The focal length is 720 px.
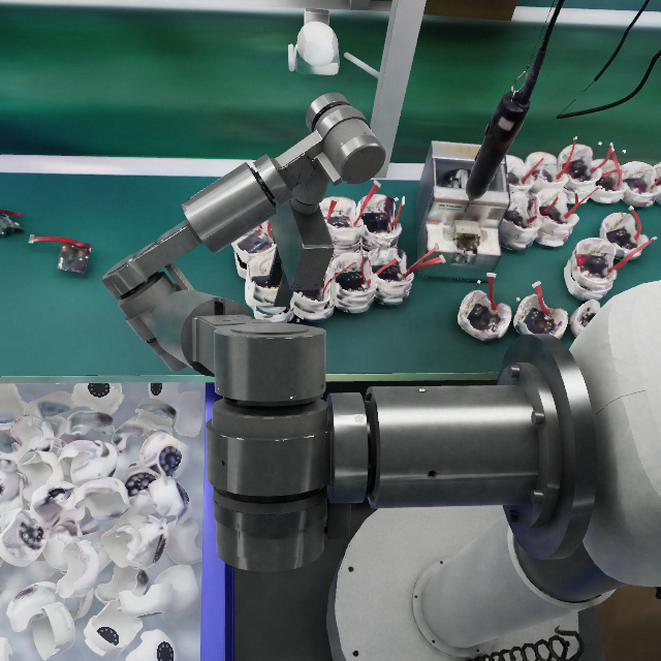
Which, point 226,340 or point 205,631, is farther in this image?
point 205,631

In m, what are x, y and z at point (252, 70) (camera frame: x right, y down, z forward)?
(-0.159, -0.530, 1.470)

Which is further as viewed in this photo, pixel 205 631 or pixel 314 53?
pixel 314 53

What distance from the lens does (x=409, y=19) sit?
1.063 m

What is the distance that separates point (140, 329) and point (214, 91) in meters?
0.744

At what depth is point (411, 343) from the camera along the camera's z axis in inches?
47.85

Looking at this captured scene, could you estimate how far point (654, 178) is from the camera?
1.396 metres

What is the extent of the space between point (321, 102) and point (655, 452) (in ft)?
1.840

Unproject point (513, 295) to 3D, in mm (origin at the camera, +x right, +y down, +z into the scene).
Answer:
(325, -61, 1277)

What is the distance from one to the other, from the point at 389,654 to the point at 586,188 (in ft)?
3.219

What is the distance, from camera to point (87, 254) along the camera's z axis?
47.94 inches

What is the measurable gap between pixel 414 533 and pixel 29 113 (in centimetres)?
115.3

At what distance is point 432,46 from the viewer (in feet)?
5.080

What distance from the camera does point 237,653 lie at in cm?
166.2

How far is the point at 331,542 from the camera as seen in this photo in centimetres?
179.6

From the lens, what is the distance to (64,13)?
150.6 centimetres

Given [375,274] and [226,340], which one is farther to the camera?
[375,274]

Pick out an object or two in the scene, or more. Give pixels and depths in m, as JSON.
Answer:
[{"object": "black cylinder", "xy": [499, 129], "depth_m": 0.999}, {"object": "white housing", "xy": [580, 177], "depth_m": 1.365}]
